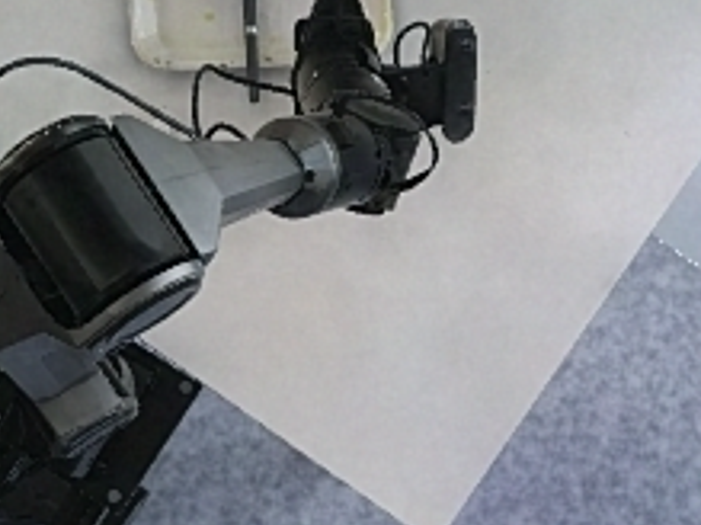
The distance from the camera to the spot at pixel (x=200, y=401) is 1878 mm.
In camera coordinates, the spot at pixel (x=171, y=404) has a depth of 1136 mm.
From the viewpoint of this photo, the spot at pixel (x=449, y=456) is 1155 mm away.
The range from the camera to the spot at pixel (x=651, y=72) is 1205 mm.
